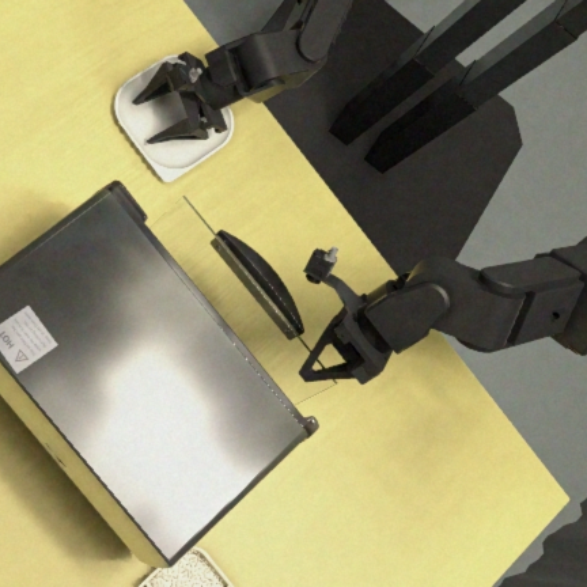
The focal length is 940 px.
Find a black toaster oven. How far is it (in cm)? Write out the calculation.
Pixel: (86, 328)
Edge pixels: (50, 228), (260, 480)
Span in pixels = sqrt((260 - 50)^2 + (480 - 228)^2) = 328 px
Physical span: about 35.0 cm
Distance from the camera = focal length * physical span / span in pixels = 940 * 35.0 / 328 = 100.3 cm
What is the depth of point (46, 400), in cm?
95.9
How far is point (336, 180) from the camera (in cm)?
191.3
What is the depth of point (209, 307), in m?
1.03
